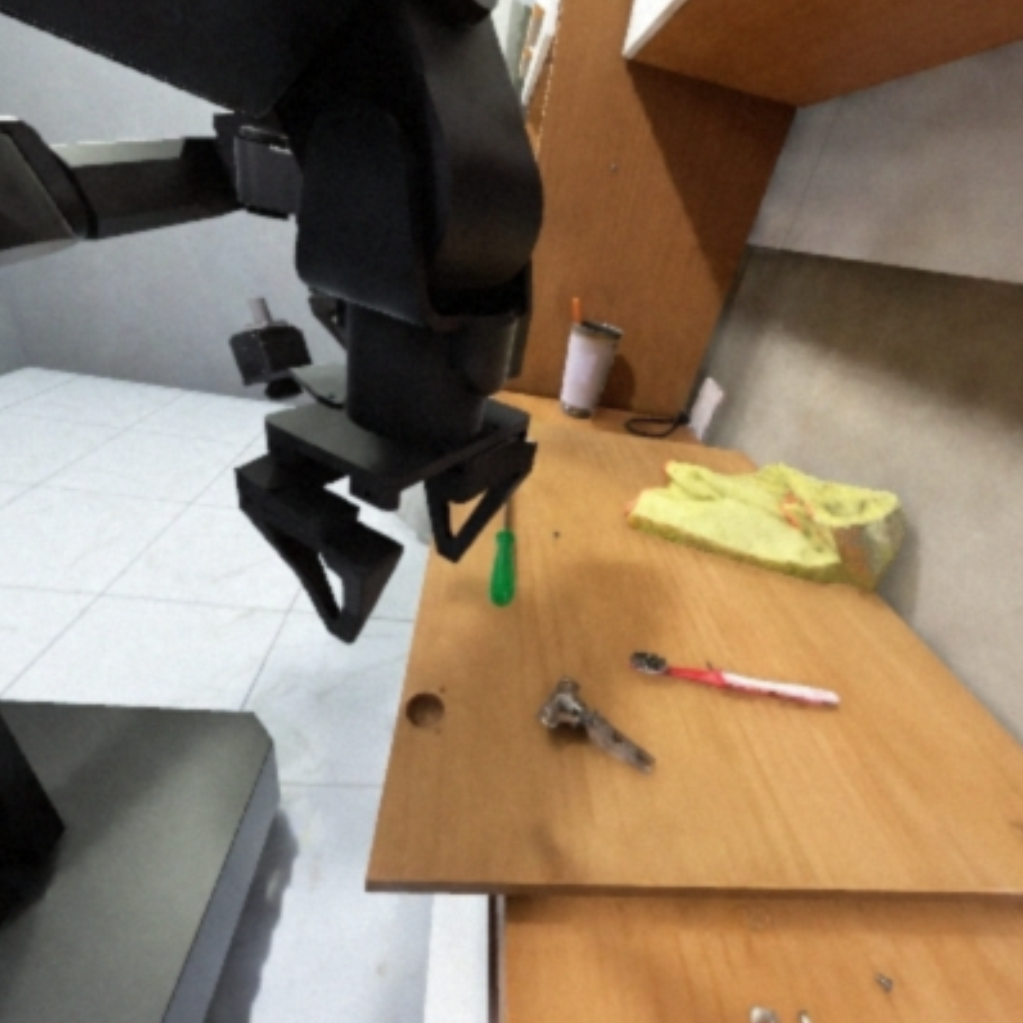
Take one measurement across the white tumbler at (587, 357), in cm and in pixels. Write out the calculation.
Real size ~ 18.6 cm
Opposite edges: (568, 416), (599, 324)
Apparent size = sqrt((599 - 568)**2 + (416 - 324)**2) = 97 px
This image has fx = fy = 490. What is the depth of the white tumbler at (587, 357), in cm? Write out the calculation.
Depth = focal length * real size / apparent size = 490 * 18.6 / 97 = 94.0 cm
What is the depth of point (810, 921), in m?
0.29
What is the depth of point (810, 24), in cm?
53.8
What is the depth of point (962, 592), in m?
0.48
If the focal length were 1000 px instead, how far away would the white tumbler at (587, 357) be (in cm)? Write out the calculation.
Depth = focal length * real size / apparent size = 1000 * 18.6 / 97 = 191.8 cm
